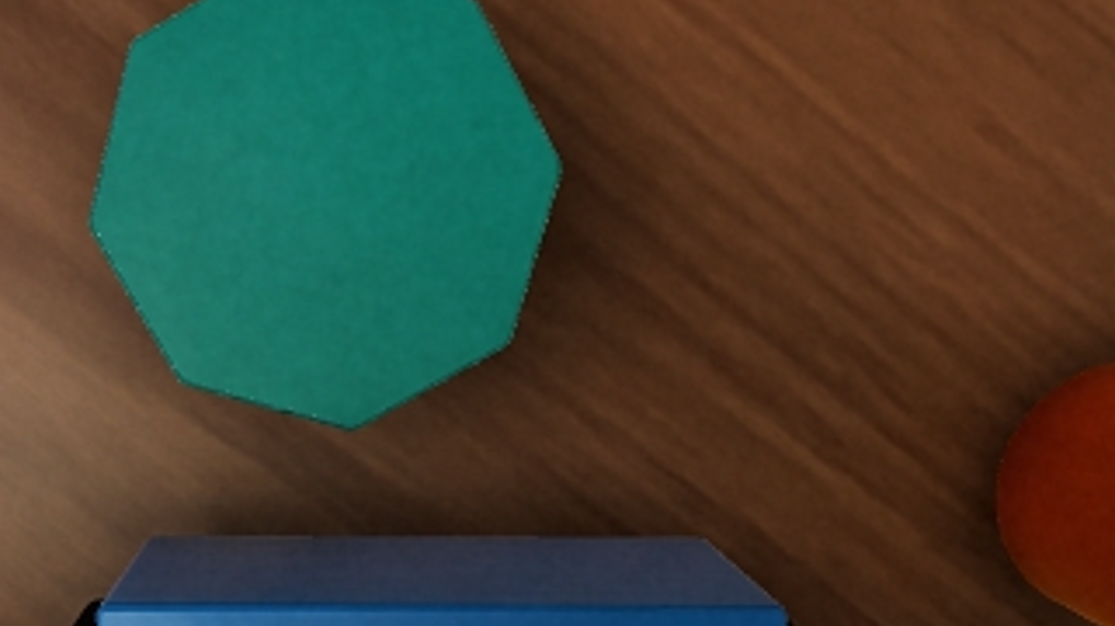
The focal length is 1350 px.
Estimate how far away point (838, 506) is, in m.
0.15
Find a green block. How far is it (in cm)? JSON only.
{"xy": [331, 151], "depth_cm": 10.5}
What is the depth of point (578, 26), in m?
0.14
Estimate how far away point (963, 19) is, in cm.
14.3
